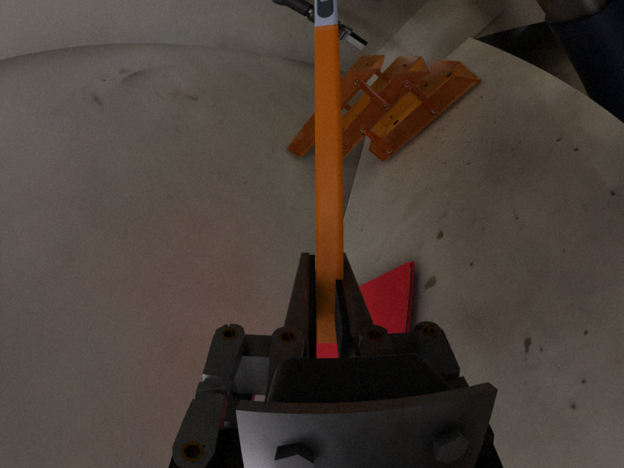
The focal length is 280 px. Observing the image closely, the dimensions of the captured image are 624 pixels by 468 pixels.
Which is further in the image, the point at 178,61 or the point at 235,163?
the point at 178,61

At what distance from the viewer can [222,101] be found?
0.74m

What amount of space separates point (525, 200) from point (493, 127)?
0.655 ft

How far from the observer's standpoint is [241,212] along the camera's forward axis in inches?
23.68

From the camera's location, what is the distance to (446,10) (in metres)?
1.14

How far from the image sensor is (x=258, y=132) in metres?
0.76

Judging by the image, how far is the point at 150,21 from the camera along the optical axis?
0.60 meters

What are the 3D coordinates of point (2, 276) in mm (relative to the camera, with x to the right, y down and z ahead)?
(-492, 67, 250)

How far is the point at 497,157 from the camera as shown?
35.0 centimetres

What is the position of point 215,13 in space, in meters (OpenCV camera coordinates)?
(-0.332, -0.757, 0.726)

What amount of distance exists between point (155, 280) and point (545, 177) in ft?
1.94

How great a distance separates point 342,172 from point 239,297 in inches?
17.07

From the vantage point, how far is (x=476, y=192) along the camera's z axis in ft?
1.17

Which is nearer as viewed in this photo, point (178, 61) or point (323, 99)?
point (323, 99)

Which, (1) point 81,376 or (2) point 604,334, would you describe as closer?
(2) point 604,334

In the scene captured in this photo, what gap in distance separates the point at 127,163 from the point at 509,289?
0.66 meters

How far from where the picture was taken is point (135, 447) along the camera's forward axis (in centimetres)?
27.4
